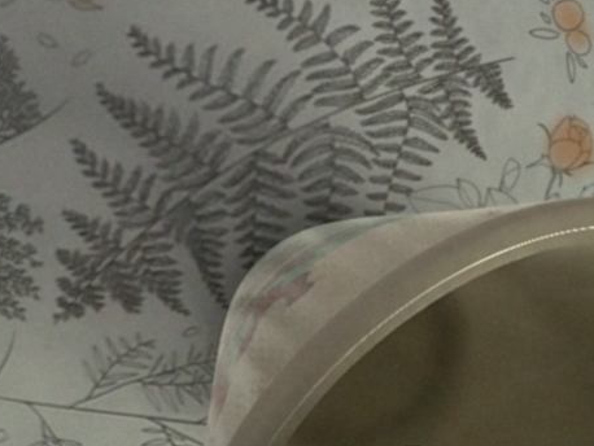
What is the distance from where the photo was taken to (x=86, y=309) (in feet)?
0.63

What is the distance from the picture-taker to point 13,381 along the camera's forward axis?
189 millimetres

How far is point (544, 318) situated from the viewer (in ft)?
0.46

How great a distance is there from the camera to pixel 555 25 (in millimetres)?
208

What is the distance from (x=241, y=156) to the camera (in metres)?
0.20

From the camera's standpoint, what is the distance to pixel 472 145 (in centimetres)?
20.6

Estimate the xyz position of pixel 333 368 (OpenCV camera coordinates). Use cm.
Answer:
(0.3, 1.3, 5.9)

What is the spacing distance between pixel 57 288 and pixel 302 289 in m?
0.12

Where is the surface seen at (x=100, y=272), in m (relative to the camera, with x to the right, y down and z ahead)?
(-0.058, 0.014, 0.192)

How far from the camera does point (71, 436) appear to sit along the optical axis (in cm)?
19.2

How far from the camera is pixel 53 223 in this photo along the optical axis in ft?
0.62

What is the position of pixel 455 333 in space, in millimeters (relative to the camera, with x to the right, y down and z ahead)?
(48, 32, 195)

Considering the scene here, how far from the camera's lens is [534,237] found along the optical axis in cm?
6.1
